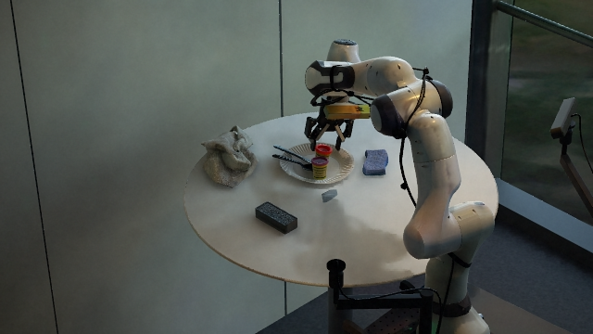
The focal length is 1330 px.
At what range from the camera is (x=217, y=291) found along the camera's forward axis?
477.1 cm

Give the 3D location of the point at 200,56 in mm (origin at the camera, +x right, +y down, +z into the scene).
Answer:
(-306, -353, 4244)

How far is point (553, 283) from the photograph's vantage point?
5.268 m

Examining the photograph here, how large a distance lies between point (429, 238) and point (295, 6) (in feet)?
4.571

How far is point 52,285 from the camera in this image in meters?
4.195

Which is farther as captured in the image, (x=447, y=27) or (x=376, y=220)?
(x=447, y=27)

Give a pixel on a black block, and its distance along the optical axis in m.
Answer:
(268,211), 3.741 m

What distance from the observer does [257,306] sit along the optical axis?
496.7 centimetres

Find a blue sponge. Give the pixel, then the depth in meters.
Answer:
(379,164), 3.956 meters

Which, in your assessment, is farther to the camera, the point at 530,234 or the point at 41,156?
the point at 530,234

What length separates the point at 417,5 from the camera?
16.110 feet

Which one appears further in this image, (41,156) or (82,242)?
(82,242)

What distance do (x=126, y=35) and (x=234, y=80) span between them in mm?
517

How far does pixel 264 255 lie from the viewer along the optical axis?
3.616 metres

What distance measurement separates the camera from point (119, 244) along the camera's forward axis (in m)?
4.332

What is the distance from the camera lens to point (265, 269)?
3.563 m

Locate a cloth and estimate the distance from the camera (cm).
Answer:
(238, 162), 394.0 cm

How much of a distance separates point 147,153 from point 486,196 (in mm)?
1112

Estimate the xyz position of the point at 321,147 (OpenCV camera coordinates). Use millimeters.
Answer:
(76, -57, 3980)

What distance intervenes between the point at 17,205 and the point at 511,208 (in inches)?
93.28
